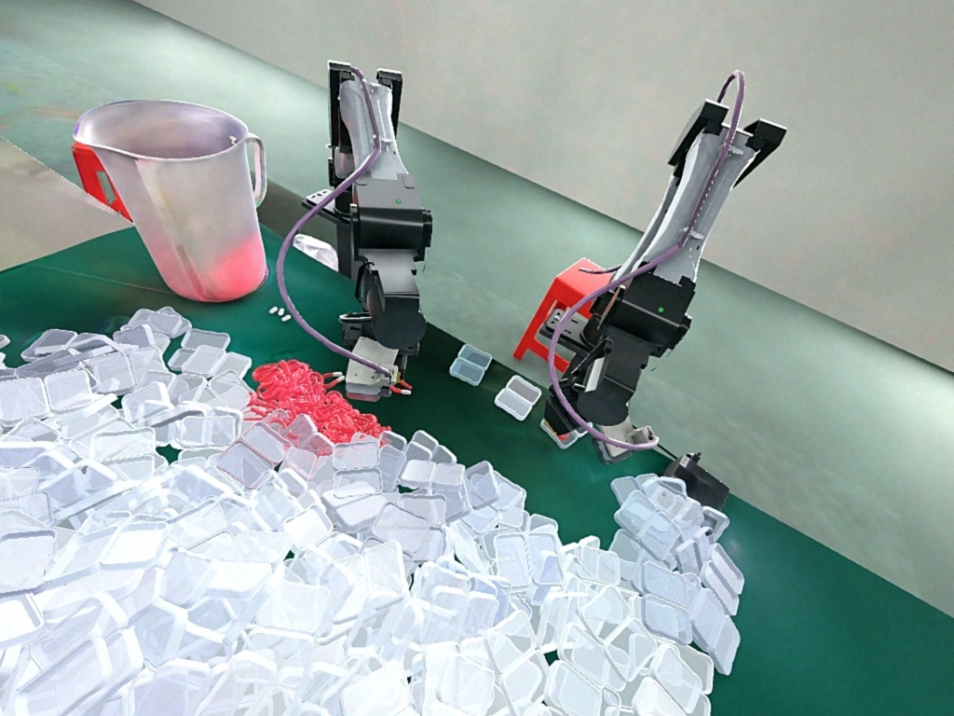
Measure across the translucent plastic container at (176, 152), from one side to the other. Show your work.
Physical size ≈ 23.1 cm
Edge pixels: (134, 223), (262, 142)
Size in pixels = √((262 − 134)² + (223 − 142)²) = 151 px
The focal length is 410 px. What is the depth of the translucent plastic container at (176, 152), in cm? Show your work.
Depth = focal length × physical size ÷ size in pixels = 410 × 23.1 ÷ 151 = 62.7 cm
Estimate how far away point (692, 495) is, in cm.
59.7
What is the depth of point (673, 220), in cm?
44.9
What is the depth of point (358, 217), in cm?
43.2
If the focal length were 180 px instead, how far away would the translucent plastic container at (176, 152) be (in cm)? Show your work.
Depth = focal length × physical size ÷ size in pixels = 180 × 23.1 ÷ 151 = 27.5 cm
